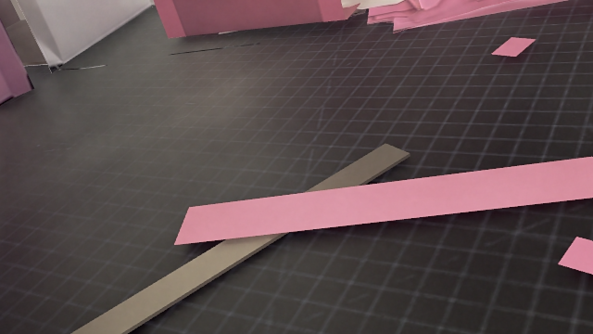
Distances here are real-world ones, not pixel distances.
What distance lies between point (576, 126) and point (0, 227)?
226 millimetres

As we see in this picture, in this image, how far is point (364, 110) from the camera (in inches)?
10.72

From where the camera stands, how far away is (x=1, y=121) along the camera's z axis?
0.374 m

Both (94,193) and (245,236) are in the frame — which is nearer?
(245,236)

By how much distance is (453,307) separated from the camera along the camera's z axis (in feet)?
0.549

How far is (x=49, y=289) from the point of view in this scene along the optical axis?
219mm

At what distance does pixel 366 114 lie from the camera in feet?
0.883

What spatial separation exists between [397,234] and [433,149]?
48 millimetres

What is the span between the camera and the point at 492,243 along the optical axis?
184 millimetres

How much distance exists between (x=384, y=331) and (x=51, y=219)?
155mm

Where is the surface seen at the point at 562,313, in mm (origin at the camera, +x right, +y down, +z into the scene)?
(65, 36, 157)

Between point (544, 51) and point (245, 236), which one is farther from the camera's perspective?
point (544, 51)

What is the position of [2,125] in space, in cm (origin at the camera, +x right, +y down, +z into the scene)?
(-16.8, -2.4, 36.7)

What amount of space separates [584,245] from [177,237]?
125 millimetres

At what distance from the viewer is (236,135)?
0.927 feet

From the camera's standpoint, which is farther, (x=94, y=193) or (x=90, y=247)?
(x=94, y=193)

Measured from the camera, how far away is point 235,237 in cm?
21.0
